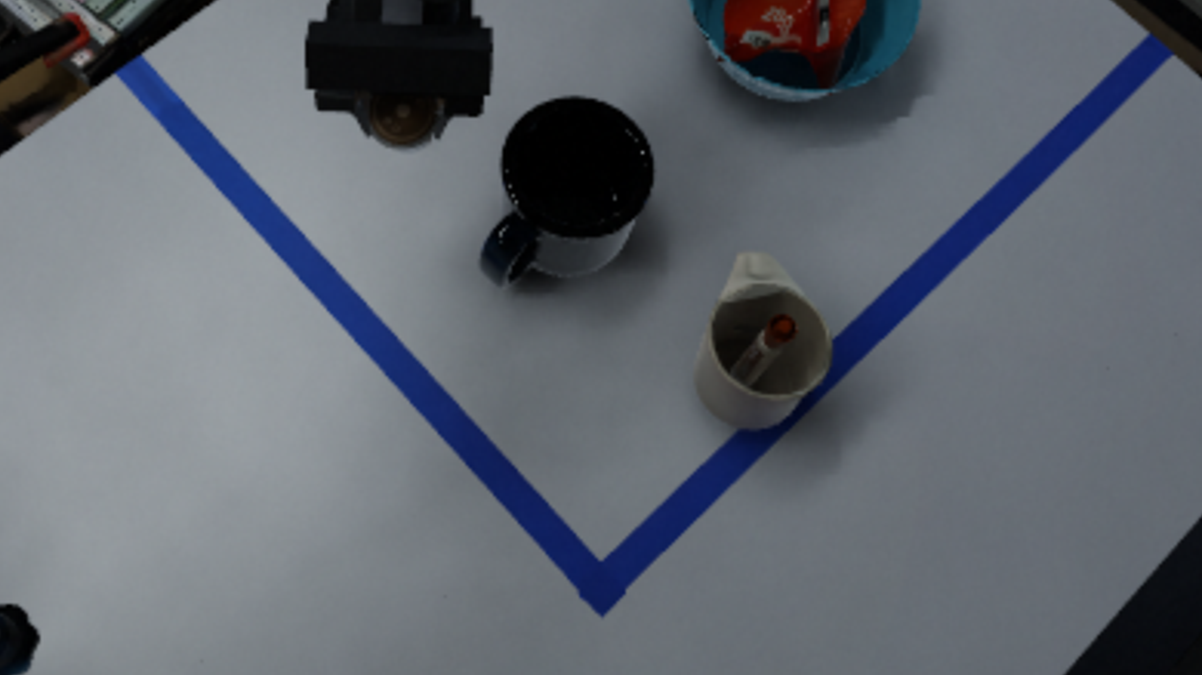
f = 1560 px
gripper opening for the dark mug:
9.2 cm
